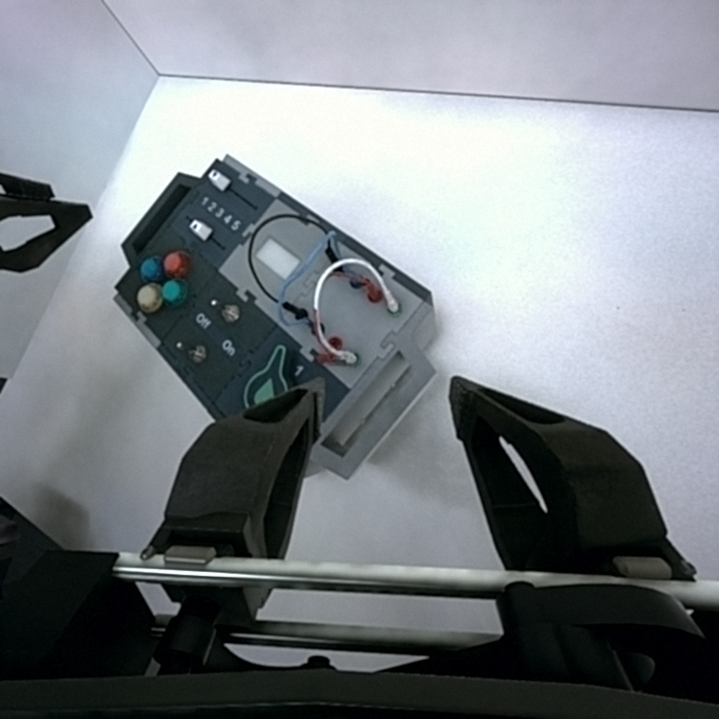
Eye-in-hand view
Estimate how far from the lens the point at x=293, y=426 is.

0.101 metres.

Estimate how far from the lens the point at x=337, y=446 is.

0.299 metres.

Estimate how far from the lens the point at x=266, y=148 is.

0.473 metres.

